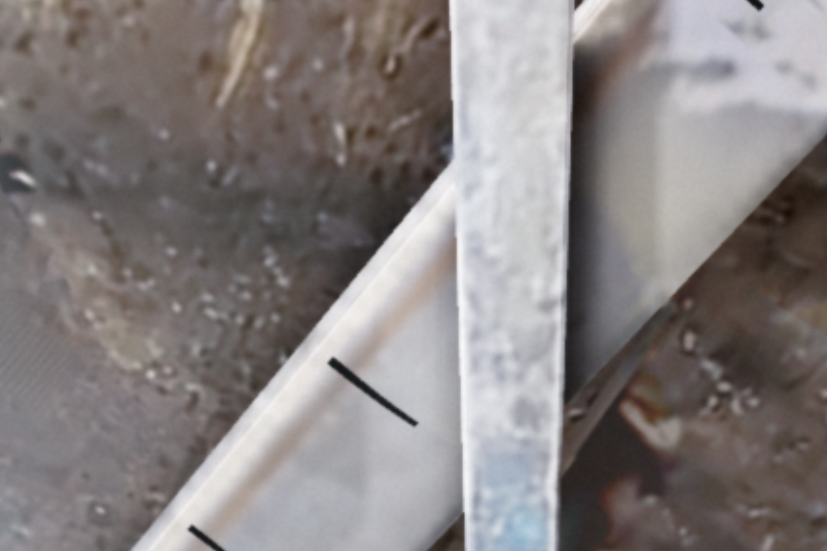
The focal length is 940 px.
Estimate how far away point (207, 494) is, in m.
0.202
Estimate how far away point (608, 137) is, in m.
0.174
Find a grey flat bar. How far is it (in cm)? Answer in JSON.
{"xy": [515, 461], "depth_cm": 18.8}
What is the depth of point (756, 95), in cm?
17.1
